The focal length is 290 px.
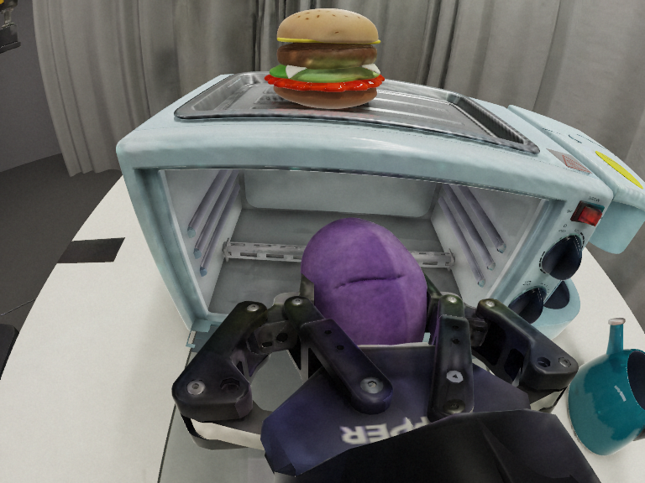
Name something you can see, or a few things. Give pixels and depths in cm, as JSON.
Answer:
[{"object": "grey metal baking tray", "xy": [249, 101], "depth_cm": 19.5}, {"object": "toy hamburger", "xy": [334, 48], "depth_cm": 14.9}]

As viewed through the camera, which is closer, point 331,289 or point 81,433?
point 331,289

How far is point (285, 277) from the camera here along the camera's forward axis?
0.908ft

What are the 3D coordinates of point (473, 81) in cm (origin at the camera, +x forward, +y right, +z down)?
(105.1, 66.8, -70.9)

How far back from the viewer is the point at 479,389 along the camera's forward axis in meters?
0.07

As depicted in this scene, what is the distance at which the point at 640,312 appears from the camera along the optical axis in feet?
1.19

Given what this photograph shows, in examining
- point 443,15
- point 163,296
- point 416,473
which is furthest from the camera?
point 443,15

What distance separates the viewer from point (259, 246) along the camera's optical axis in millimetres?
296

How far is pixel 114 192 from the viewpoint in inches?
17.50

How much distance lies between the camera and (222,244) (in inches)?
11.16

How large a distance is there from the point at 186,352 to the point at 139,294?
0.10 metres

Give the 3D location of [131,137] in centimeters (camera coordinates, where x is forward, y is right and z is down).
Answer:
(12.1, -9.7, -5.3)

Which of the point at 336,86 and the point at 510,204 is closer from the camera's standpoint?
the point at 336,86

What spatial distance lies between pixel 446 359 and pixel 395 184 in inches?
10.71

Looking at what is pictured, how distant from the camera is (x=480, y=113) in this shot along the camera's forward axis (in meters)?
0.21

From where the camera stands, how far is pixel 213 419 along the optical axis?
6.9 cm

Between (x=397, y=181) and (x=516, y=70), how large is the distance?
0.94 meters

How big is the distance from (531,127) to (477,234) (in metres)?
0.12
